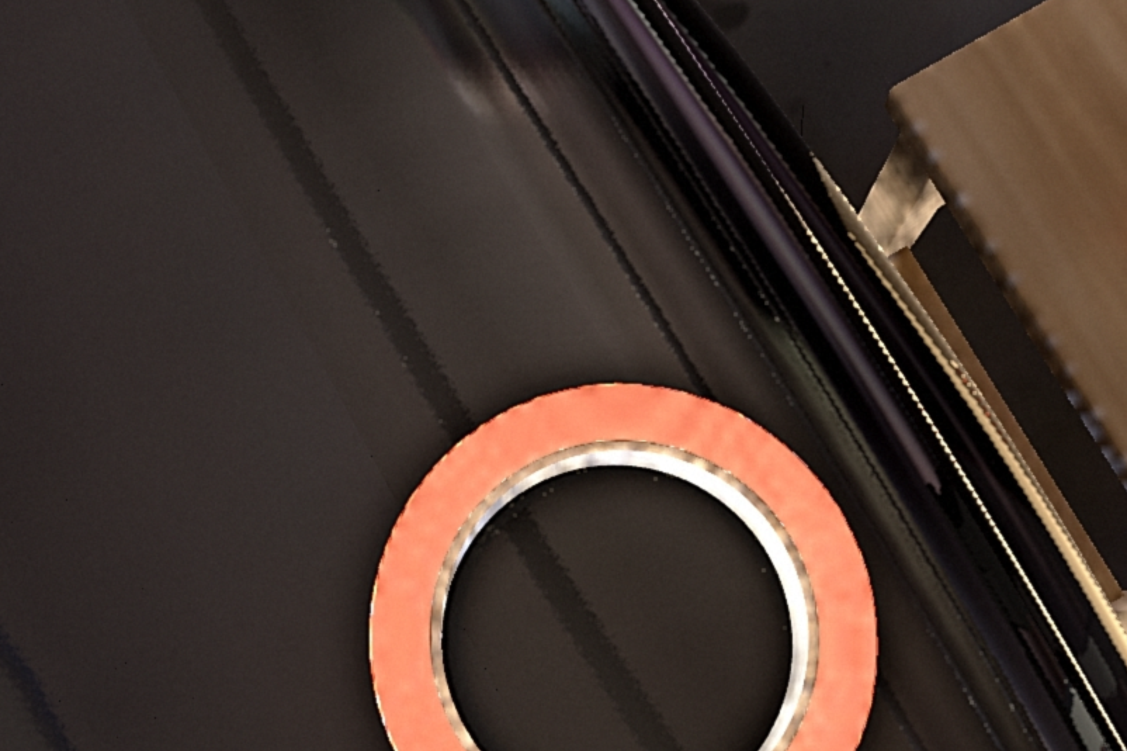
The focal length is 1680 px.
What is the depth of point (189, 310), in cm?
36.4
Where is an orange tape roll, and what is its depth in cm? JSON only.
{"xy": [685, 432], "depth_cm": 33.9}
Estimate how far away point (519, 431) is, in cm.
33.7
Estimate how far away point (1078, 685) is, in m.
0.359
